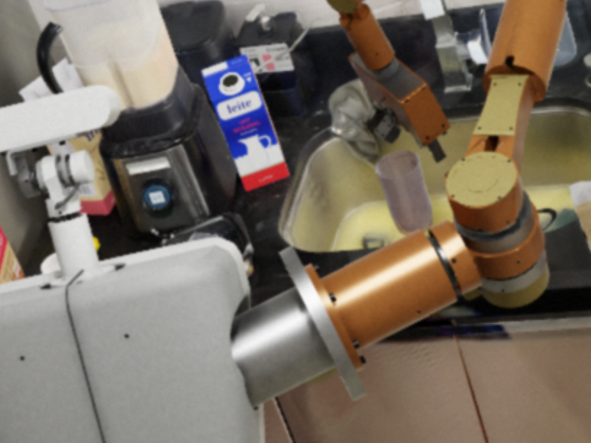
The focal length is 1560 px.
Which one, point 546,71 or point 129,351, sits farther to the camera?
point 546,71

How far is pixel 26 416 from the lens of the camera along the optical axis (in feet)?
5.011

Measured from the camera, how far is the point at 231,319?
1.512m

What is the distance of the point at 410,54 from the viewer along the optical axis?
254.8 centimetres

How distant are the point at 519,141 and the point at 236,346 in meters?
0.346

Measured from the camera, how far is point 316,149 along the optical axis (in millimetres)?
2481

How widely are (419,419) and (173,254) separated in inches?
30.90

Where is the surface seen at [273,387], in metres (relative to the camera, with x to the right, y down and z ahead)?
(-0.022, 0.164, 1.543)

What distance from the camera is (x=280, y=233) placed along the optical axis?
2.303m

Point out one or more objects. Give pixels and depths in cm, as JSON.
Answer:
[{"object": "clear blender jar", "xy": [96, 35], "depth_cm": 217.1}]

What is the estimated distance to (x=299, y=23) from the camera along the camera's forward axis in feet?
8.292

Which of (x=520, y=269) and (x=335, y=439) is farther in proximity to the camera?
(x=335, y=439)

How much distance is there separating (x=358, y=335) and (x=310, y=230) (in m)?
0.890

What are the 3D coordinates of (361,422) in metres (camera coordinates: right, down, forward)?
(0.096, 0.292, 2.280)

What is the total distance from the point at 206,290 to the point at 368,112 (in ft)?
3.324

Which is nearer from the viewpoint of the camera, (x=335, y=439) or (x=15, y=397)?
(x=15, y=397)

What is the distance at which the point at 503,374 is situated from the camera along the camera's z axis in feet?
7.082

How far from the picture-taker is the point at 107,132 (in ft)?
7.510
